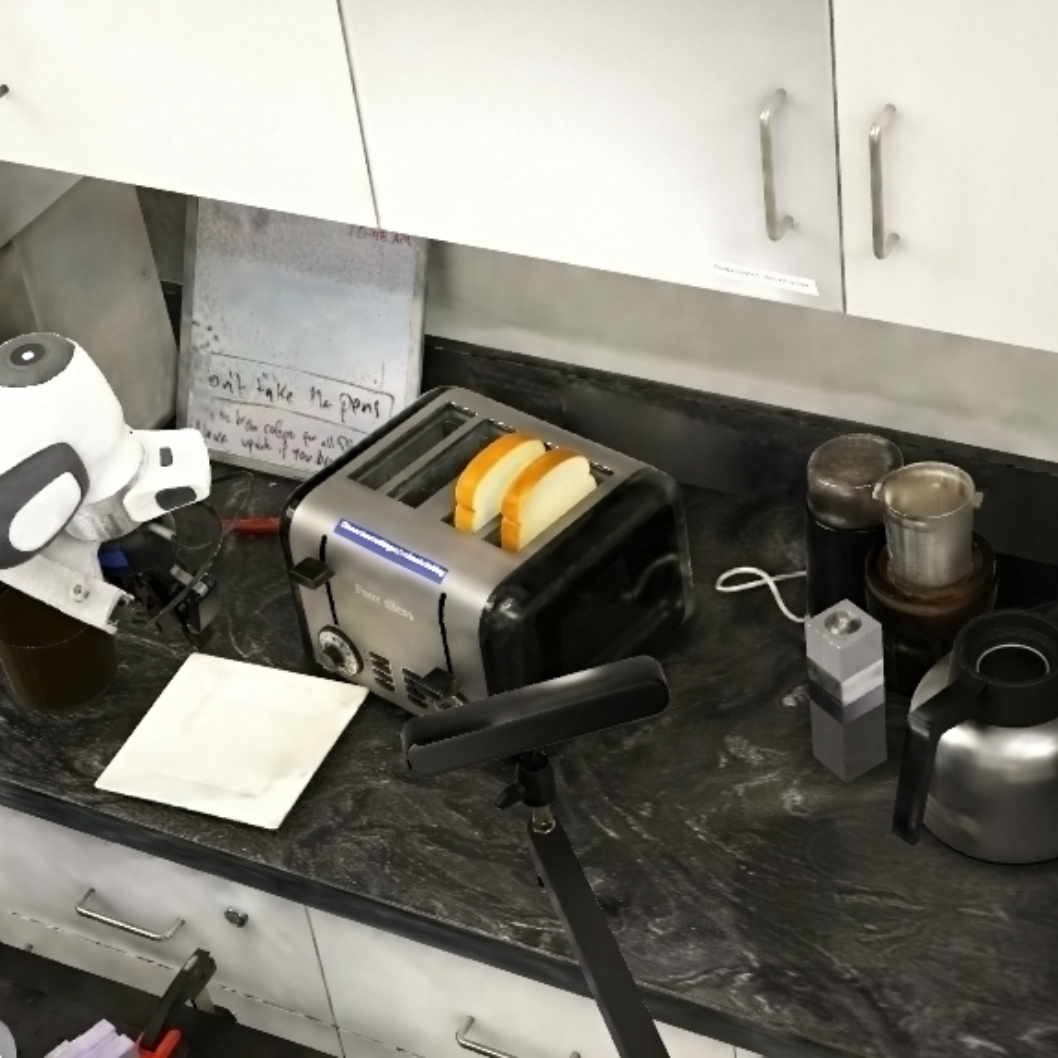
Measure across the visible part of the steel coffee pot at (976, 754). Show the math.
Physical size ≈ 20.6 cm
Opposite edges: (994, 864), (1032, 608)
Size in the image = √((1032 - 994)² + (864 - 608)²) = 259 px
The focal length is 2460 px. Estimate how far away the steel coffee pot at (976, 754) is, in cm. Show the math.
Distance from the camera = focal length · physical size / size in the image = 2460 · 20.6 / 259 = 195.7 cm
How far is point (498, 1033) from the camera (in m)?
2.06
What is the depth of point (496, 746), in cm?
157.2
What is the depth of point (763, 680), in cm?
216.1
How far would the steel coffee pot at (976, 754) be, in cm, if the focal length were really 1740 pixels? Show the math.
Distance from the camera = focal length · physical size / size in the image = 1740 · 20.6 / 259 = 138.4 cm
